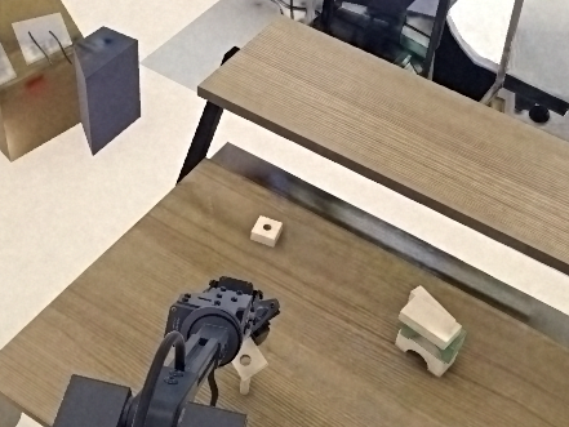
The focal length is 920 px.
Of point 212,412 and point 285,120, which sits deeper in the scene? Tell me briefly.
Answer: Point 285,120, by depth.
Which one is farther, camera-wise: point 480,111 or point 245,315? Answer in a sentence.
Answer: Point 480,111 is further.
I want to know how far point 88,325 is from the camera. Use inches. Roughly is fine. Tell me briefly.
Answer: About 40 inches from the camera.
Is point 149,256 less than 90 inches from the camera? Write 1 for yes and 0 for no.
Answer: 1
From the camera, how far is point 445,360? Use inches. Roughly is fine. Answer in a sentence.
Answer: That's 39 inches.
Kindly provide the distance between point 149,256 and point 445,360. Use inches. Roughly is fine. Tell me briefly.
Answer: About 14 inches.
